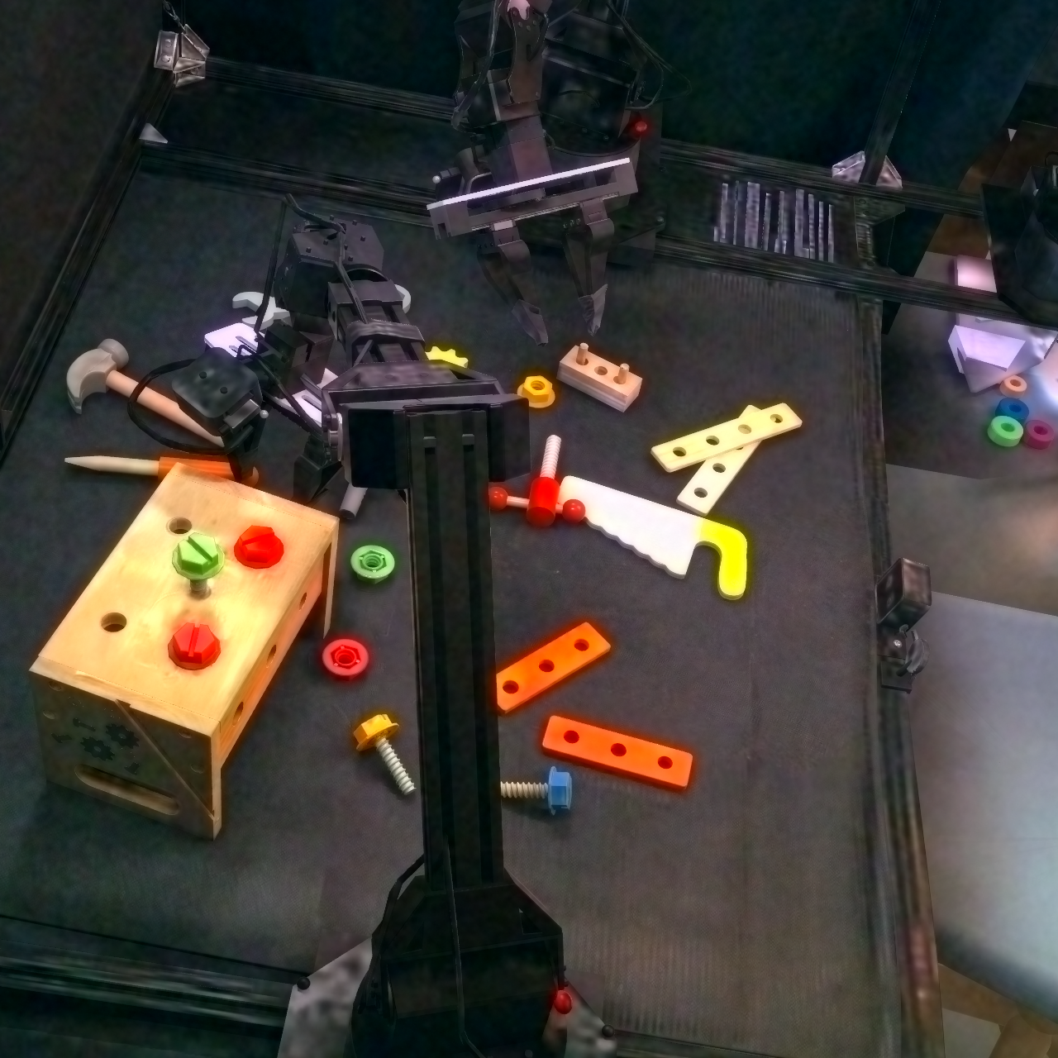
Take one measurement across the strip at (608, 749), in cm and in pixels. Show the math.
True span ≈ 10.9 cm
Endpoints: (545, 732), (689, 772)
Apparent span = √((689 - 545)² + (772 - 732)²) = 149 px
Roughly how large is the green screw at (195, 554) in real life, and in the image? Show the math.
True span ≈ 3.1 cm
Endpoints: (183, 539), (212, 577)
Apparent span = √((212 - 183)² + (577 - 539)²) = 48 px
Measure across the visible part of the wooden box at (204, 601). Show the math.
True span ≈ 23.9 cm
Endpoints: (97, 799), (264, 491)
Apparent span = √((264 - 97)² + (799 - 491)²) = 350 px
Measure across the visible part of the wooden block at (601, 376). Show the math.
True span ≈ 7.5 cm
Endpoints: (563, 357), (637, 394)
Apparent span = √((637 - 563)² + (394 - 357)²) = 83 px
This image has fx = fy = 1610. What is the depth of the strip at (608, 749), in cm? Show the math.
Distance = focal length · true span / apparent span = 1610 · 10.9 / 149 = 117.8 cm
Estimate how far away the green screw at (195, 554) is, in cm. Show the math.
Distance = focal length · true span / apparent span = 1610 · 3.1 / 48 = 104.0 cm
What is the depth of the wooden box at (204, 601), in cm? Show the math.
Distance = focal length · true span / apparent span = 1610 · 23.9 / 350 = 109.9 cm
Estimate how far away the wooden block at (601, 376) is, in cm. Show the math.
Distance = focal length · true span / apparent span = 1610 · 7.5 / 83 = 145.5 cm
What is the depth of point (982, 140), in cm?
174.0
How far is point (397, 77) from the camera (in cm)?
174.9
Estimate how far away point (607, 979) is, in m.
1.065
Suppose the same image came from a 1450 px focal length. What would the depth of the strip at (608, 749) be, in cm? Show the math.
Distance = focal length · true span / apparent span = 1450 · 10.9 / 149 = 106.1 cm
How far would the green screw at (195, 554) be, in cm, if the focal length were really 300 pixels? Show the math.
Distance = focal length · true span / apparent span = 300 · 3.1 / 48 = 19.4 cm
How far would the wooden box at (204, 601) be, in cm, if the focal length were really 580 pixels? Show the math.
Distance = focal length · true span / apparent span = 580 · 23.9 / 350 = 39.6 cm
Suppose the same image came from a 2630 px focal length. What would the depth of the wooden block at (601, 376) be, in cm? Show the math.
Distance = focal length · true span / apparent span = 2630 · 7.5 / 83 = 237.7 cm
